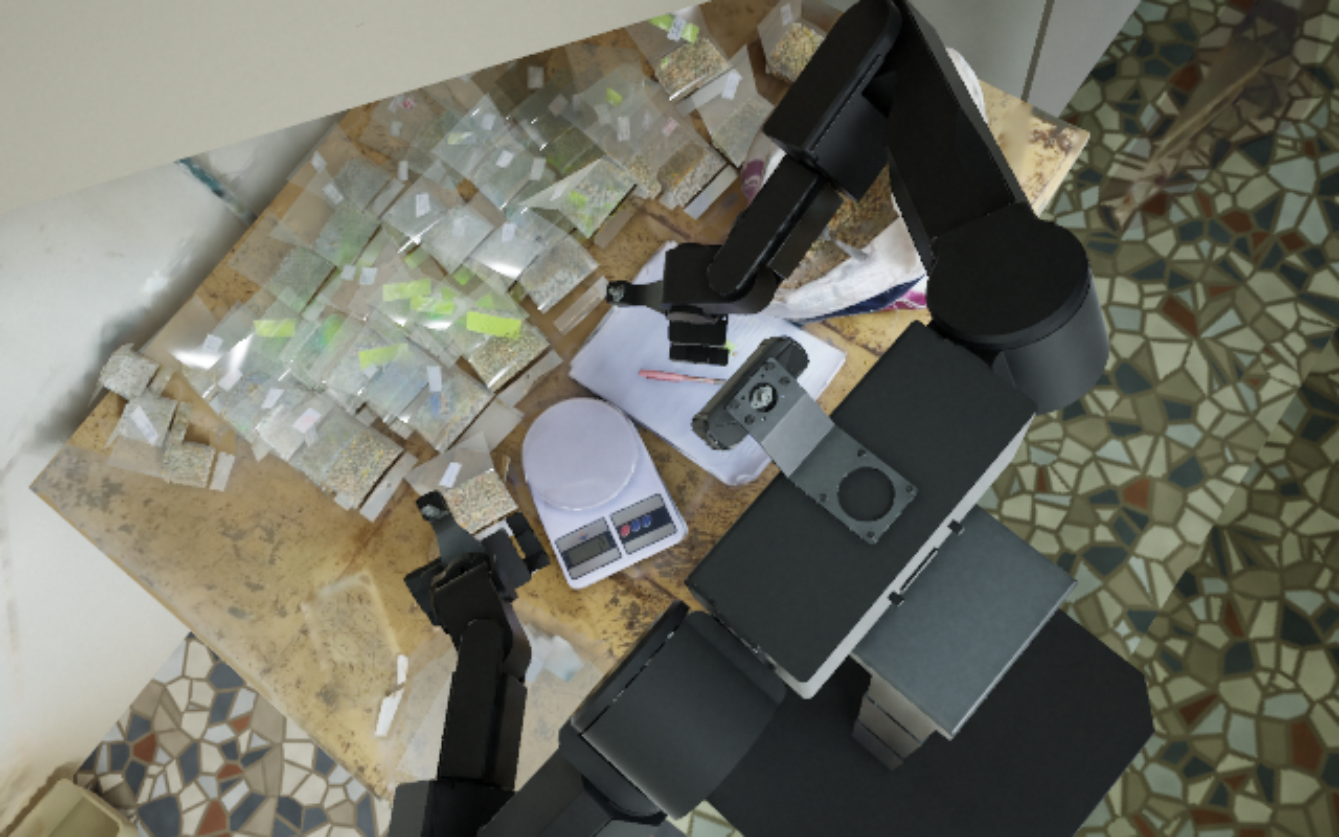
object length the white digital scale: 0.2 metres
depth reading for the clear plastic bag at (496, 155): 1.6 metres
